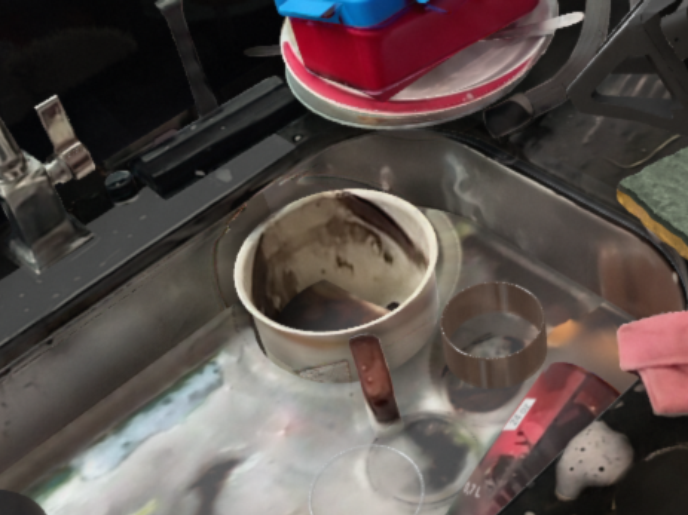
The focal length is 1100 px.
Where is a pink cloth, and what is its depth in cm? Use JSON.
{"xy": [681, 376], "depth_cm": 65.3}
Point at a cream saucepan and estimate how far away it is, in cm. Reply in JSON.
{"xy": [400, 239], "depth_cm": 89.0}
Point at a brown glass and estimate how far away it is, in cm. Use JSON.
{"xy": [526, 300], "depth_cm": 82.3}
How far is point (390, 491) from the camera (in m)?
0.747
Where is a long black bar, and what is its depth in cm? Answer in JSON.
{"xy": [174, 165], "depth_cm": 84.2}
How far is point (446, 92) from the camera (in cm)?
81.9
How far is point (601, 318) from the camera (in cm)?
83.2
